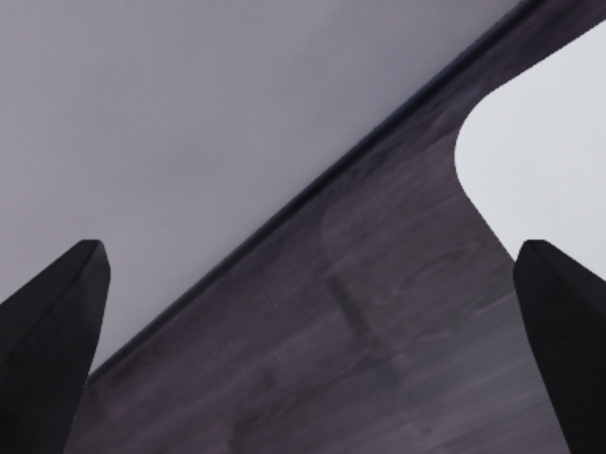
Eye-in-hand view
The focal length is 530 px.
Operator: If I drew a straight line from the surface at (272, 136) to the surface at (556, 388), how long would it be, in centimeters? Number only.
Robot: 86.7
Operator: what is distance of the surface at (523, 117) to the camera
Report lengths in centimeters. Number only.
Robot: 35.3
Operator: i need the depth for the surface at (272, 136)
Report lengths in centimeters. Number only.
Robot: 94.1
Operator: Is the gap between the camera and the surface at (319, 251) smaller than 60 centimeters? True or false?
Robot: False.
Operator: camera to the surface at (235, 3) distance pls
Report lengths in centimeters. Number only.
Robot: 63.3
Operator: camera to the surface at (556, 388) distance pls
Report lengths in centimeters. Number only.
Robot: 10.1
